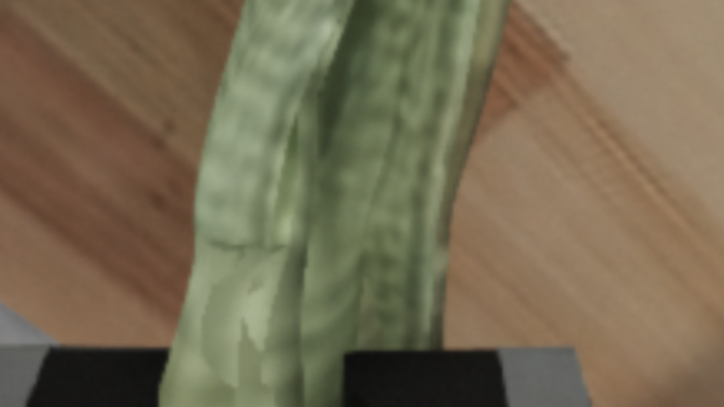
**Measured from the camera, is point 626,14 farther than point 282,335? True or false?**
True.

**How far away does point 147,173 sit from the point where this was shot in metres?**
Roughly 0.206 metres.

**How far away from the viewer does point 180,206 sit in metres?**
Roughly 0.209 metres.

